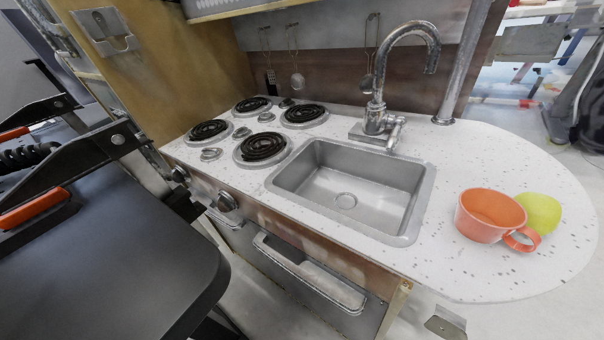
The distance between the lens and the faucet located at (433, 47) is 30.8 centimeters.
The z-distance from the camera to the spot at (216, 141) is 50.3 centimeters.
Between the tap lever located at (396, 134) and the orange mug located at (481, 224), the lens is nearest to the orange mug.
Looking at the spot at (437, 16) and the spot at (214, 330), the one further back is the spot at (214, 330).
